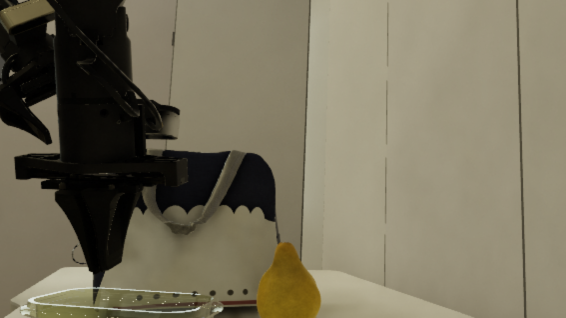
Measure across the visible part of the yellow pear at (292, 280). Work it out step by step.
Physical size ~ 6.1 cm
Edge pixels: (260, 280), (314, 280)
Apparent size = 314 - 260 = 54 px
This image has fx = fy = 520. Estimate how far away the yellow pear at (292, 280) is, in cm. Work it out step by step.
Depth = focal length * physical size / apparent size = 520 * 6.1 / 54 = 58.7 cm
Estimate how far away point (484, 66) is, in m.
0.725
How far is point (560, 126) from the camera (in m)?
0.574
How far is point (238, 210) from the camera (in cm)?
65.3
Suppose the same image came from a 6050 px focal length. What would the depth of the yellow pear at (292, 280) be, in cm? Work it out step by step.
Depth = focal length * physical size / apparent size = 6050 * 6.1 / 54 = 683.4 cm
